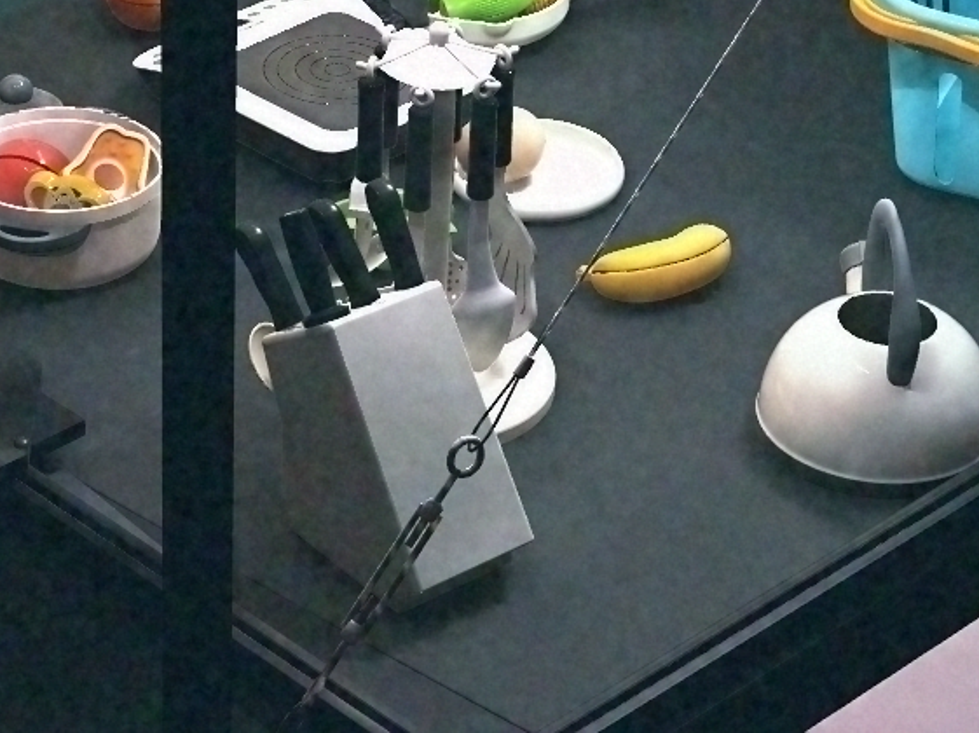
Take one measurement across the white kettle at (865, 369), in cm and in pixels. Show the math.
Physical size ≈ 11.7 cm
Endpoints: (757, 435), (951, 317)
Apparent size = sqrt((951 - 757)^2 + (435 - 317)^2) = 227 px
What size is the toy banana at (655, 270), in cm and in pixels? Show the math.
Physical size ≈ 8.0 cm
Endpoints: (597, 289), (729, 246)
Apparent size = sqrt((729 - 597)^2 + (289 - 246)^2) = 139 px
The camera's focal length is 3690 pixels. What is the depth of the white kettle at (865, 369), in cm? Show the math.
Depth = focal length * physical size / apparent size = 3690 * 11.7 / 227 = 190.2 cm
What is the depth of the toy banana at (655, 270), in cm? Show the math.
Depth = focal length * physical size / apparent size = 3690 * 8.0 / 139 = 212.4 cm
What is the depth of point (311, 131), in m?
2.12
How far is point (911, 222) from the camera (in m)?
2.13
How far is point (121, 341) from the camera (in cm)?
197.8
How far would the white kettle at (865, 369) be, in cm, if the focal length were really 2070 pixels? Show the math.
Depth = focal length * physical size / apparent size = 2070 * 11.7 / 227 = 106.7 cm
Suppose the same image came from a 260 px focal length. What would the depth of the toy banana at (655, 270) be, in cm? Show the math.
Depth = focal length * physical size / apparent size = 260 * 8.0 / 139 = 15.0 cm
